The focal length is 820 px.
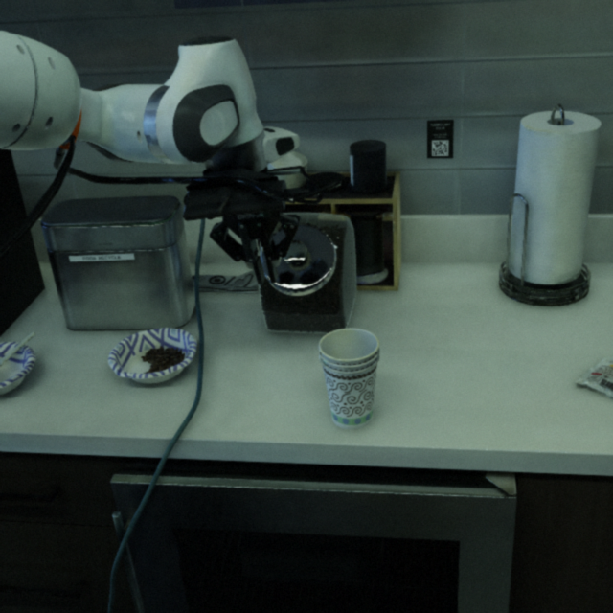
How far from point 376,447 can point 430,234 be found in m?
0.608

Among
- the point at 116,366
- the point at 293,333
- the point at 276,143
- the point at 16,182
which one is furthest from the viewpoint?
the point at 16,182

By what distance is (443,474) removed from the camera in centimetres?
120.9

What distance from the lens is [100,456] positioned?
4.226 feet

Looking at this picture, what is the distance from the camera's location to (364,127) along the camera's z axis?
5.206 ft

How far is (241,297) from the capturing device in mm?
1613

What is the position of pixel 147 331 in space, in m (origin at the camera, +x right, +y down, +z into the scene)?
(-0.281, 0.045, 1.446)

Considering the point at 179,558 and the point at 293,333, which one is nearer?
the point at 179,558

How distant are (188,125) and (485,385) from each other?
25.31 inches

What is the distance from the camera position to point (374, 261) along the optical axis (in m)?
1.591

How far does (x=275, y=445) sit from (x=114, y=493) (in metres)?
0.262

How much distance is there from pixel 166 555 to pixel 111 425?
0.227 metres

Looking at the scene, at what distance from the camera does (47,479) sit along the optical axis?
1329 mm

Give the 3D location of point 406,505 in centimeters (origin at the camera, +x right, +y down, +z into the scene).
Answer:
(14.5, 28.8, 118.2)

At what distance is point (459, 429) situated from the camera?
1.207 m

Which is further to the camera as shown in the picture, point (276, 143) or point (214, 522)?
point (214, 522)

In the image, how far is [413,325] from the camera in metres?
1.477
